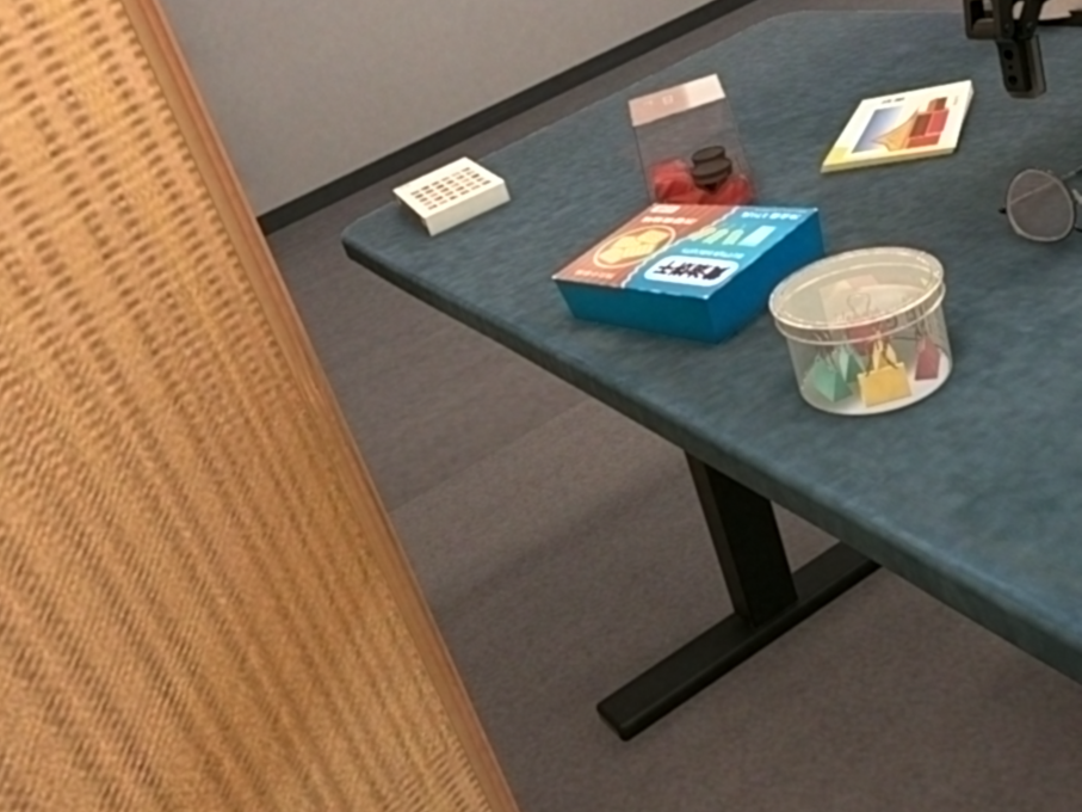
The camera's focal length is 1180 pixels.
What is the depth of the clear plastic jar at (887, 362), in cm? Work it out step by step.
Physical size ≈ 8.7 cm
Edge pixels: (798, 381), (949, 349)
Size in the image = √((949 - 798)² + (381 - 349)²) = 154 px
Distance = focal length · physical size / size in the image = 1180 · 8.7 / 154 = 66.7 cm
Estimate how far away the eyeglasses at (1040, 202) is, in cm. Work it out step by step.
Physical size ≈ 5.0 cm
Edge pixels: (1040, 168), (1040, 242)
Size in the image = 242 - 168 = 74 px
Distance = focal length · physical size / size in the image = 1180 · 5.0 / 74 = 79.7 cm
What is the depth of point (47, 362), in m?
0.871
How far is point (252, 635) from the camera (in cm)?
100.4
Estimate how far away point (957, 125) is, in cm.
100.5
